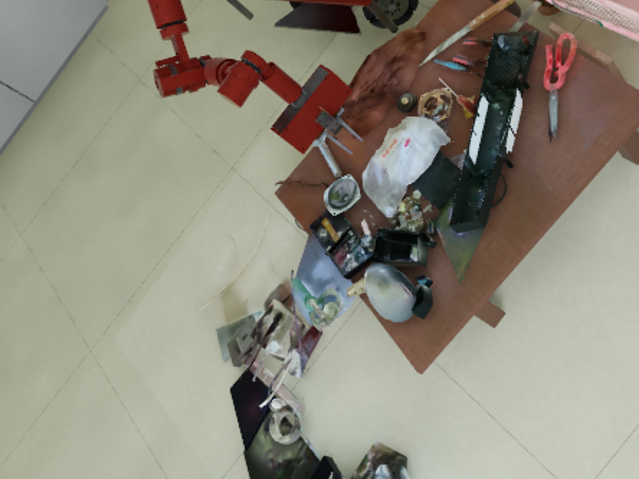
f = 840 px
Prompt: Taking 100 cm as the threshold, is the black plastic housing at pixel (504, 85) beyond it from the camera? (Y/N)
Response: Y

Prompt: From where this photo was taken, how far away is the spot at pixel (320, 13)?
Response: 215 cm

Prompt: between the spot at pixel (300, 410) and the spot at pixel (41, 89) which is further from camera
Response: the spot at pixel (41, 89)

